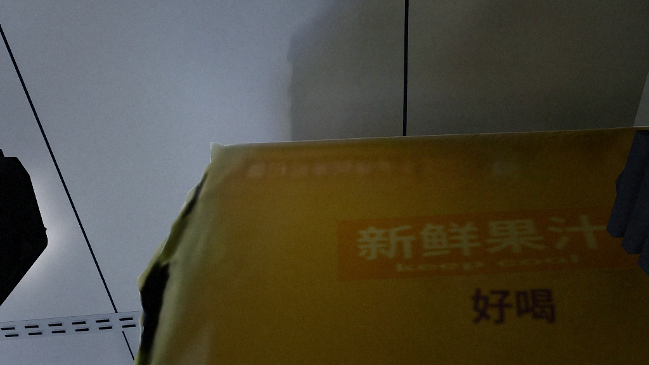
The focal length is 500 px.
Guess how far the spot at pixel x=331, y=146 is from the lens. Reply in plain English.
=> The camera is 0.344 m from the spot at pixel x=331, y=146.
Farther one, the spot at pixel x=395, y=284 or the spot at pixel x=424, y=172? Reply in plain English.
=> The spot at pixel x=424, y=172 is further away.
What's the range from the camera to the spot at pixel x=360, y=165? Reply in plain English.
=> About 0.325 m from the camera.
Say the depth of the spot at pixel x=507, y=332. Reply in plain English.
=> Approximately 0.223 m.
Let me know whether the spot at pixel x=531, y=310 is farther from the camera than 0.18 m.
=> Yes
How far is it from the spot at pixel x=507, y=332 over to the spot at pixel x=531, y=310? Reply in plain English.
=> I get 0.019 m.
